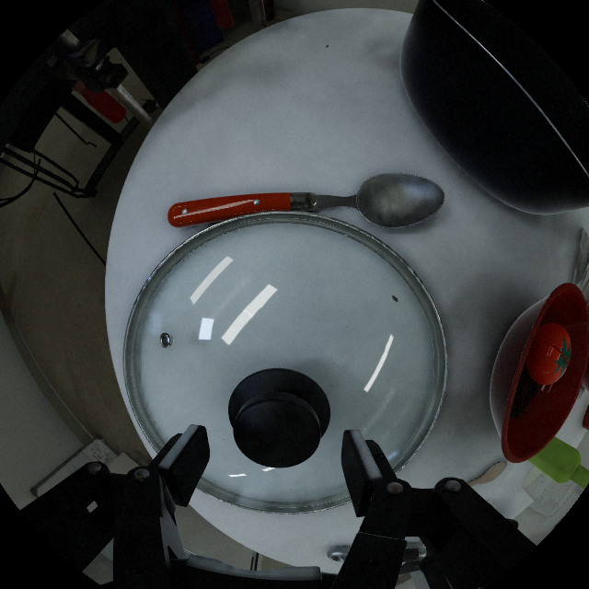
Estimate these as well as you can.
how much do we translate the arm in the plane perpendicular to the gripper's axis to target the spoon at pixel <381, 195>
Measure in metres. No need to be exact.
Right by 0.07 m / up by 0.14 m.

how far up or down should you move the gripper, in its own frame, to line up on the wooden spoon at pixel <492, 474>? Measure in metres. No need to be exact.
Down by 0.15 m.

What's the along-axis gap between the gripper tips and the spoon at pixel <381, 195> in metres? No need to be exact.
0.06 m.

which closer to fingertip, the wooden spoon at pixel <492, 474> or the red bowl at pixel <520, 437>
The red bowl.

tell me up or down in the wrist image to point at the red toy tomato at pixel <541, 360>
Up.

